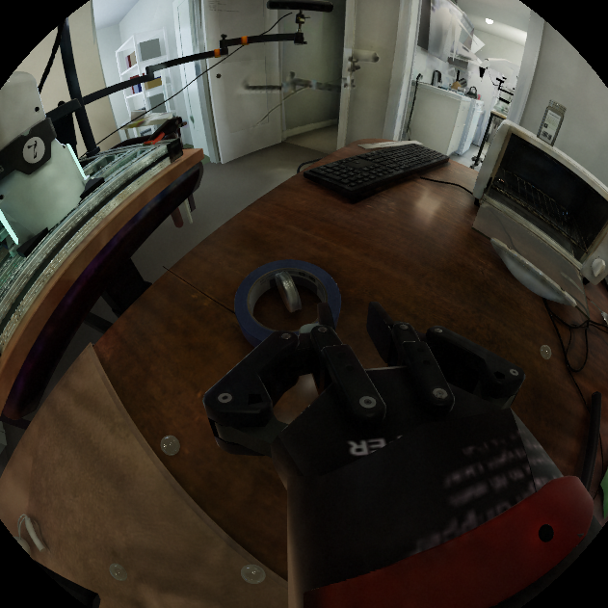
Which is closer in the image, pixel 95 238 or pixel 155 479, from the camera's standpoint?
pixel 155 479

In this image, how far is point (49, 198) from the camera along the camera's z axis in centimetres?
19.8

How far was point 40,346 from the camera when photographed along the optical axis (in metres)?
0.209

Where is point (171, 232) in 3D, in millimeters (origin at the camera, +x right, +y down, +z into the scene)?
(-948, -508, 1615)

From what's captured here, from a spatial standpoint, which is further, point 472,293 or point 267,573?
point 472,293

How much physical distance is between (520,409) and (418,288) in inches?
7.87

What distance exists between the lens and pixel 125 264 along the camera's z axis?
1.194 feet

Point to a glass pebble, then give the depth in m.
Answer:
[249, 576], 0.115 m

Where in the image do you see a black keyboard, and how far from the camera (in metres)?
(366,167), 0.467 metres

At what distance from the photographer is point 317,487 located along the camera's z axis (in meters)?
0.045

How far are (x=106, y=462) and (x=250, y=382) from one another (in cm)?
23.3

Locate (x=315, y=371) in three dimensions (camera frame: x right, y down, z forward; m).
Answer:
(0.006, 0.034, 0.127)

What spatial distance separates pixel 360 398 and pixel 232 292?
24.6 centimetres

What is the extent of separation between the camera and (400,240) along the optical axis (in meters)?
0.356

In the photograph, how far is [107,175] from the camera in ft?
1.057

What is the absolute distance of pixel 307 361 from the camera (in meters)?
0.123

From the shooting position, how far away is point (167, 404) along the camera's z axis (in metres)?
0.213

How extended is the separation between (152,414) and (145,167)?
1.256 feet

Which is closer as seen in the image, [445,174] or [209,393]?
[209,393]
